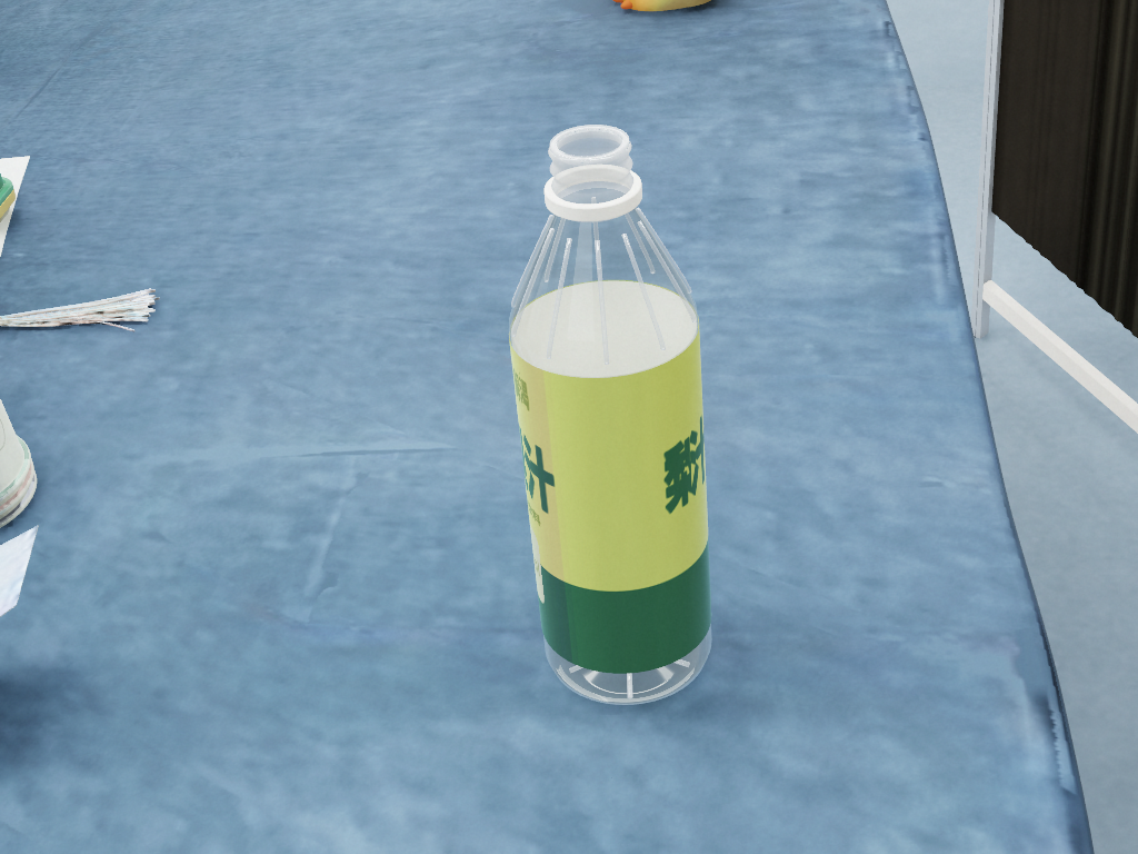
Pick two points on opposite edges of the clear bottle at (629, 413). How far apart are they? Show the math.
True size ≈ 6.2 cm
Edges: (517, 418), (703, 410)
Size in the image = √((703 - 517)² + (418 - 410)²) = 186 px
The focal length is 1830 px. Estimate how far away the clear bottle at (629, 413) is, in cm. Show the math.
Distance from the camera = focal length · true size / size in the image = 1830 · 6.2 / 186 = 61.0 cm
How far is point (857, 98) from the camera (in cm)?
109.4
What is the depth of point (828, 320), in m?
0.883
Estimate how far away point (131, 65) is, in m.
1.226
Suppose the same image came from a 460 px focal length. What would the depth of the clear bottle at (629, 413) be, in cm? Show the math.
Distance from the camera = focal length · true size / size in the image = 460 · 6.2 / 186 = 15.3 cm
